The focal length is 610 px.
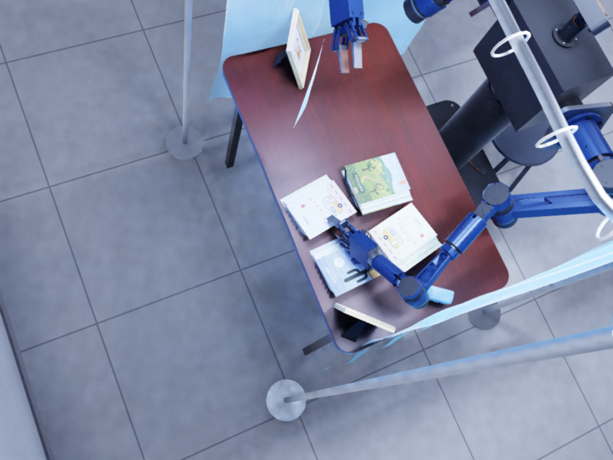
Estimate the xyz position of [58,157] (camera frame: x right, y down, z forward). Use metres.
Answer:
(-1.030, -0.302, 2.546)

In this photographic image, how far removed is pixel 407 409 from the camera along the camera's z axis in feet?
8.28

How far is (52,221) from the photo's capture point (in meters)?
2.46

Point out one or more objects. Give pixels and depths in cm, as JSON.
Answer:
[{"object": "white illustrated photo album", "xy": [303, 212], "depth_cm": 186.1}, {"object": "light blue cloth", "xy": [543, 278], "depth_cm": 103.2}, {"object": "green landscape photo album", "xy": [382, 183], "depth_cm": 191.1}]

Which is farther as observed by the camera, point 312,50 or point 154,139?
point 154,139

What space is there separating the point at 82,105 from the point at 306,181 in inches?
49.25

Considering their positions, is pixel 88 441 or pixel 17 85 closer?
pixel 88 441

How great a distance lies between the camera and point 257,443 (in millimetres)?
2371

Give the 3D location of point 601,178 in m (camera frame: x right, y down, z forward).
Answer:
(0.737, -0.129, 1.530)

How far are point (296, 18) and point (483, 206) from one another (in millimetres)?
797

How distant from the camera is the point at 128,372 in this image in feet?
7.72

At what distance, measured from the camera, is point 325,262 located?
183.5 centimetres

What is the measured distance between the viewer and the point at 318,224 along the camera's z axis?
6.073 ft

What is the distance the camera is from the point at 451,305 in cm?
189.9

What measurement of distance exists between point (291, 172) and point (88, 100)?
3.962ft

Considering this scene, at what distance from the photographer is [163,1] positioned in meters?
2.86

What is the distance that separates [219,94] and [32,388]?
129.3cm

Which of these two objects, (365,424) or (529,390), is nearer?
(365,424)
